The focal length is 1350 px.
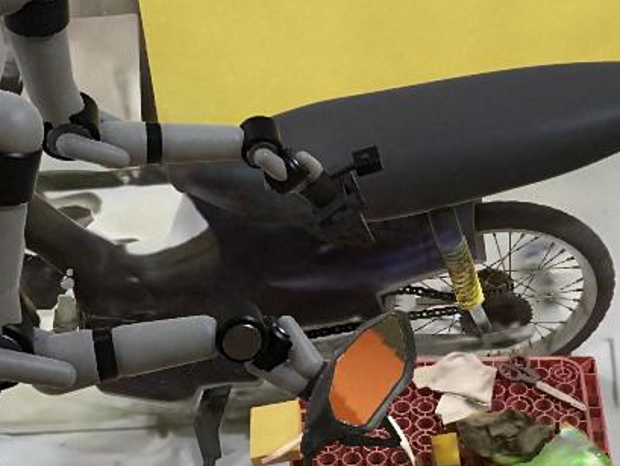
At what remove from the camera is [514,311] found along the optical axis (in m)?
2.79

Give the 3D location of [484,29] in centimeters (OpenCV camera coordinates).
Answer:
(47.3, -55.2, 365.6)

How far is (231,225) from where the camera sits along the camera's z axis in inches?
99.90

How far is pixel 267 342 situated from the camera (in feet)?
5.38

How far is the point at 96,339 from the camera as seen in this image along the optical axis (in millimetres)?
1610

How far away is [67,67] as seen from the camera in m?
1.89

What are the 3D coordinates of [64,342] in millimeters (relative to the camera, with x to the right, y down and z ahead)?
(-287, 128, 1606)

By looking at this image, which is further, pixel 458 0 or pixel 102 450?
pixel 458 0

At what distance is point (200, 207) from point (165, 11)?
114.6 cm

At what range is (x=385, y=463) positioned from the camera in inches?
77.19

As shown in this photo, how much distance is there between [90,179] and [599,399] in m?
2.14

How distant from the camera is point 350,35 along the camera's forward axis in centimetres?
365.6

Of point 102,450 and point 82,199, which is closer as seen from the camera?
point 102,450

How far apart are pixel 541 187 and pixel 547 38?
0.41 meters

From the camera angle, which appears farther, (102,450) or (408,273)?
(102,450)

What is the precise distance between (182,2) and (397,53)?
0.59 metres

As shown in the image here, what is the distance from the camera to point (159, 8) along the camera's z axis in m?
3.60
